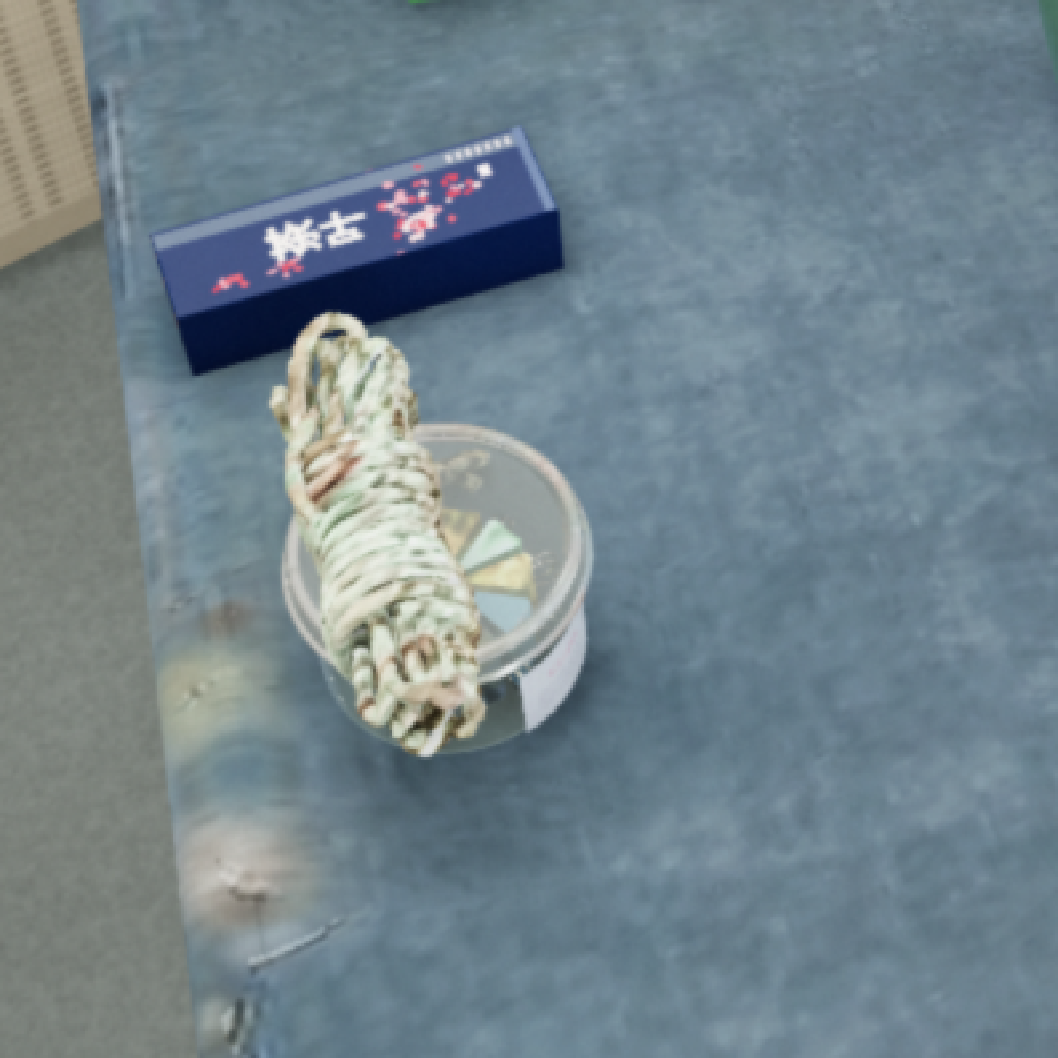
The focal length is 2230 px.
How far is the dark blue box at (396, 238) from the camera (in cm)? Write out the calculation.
Real size ~ 15.4 cm
Edge pixels: (170, 305), (551, 194)
Size in pixels = sqrt((551 - 170)**2 + (305 - 194)**2) = 397 px
Distance = focal length * real size / size in pixels = 2230 * 15.4 / 397 = 86.5 cm
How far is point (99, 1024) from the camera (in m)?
1.489
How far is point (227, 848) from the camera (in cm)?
73.7
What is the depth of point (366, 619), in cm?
67.7
